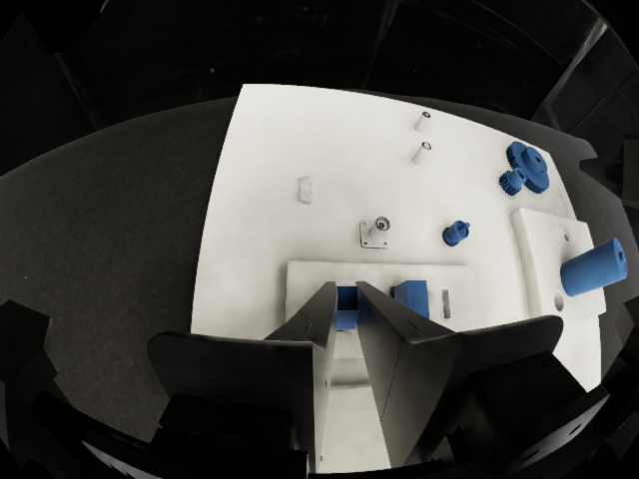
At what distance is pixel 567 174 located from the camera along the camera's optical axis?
247 millimetres

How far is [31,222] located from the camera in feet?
0.41

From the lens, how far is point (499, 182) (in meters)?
0.19

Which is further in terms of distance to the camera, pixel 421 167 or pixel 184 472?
pixel 421 167

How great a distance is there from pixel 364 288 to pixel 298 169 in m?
0.10

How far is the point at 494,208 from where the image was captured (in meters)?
0.18

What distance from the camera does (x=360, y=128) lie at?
188mm

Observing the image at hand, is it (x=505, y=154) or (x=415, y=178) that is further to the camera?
(x=505, y=154)

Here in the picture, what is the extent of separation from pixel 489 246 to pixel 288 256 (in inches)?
5.75

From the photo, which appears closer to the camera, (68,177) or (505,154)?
(68,177)

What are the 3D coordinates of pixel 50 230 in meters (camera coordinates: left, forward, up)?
(0.216, 0.127, 0.008)

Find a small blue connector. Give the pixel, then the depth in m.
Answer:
(452, 234), 0.150 m

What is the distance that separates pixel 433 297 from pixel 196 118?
215 millimetres

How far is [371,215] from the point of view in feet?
0.52

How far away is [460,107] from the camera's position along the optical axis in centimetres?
24.0

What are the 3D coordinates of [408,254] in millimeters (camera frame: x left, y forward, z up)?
(-55, 152, -9)

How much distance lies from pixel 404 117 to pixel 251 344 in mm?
226

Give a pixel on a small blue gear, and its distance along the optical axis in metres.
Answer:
(507, 179), 0.183 metres

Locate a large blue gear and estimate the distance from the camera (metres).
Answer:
[527, 157], 0.193 metres

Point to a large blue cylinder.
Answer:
(604,266)

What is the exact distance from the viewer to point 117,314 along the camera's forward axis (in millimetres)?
119
